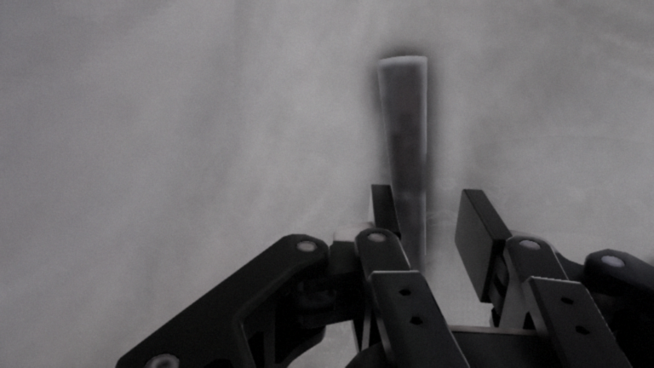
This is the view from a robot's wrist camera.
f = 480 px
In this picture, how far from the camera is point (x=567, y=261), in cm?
Maybe 13.0 cm.
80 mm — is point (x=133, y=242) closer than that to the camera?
no
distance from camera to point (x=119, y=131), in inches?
It's roughly 4.9 in from the lens.
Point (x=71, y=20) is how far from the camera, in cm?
Depth: 9.3 cm.
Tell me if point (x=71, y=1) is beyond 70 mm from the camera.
yes
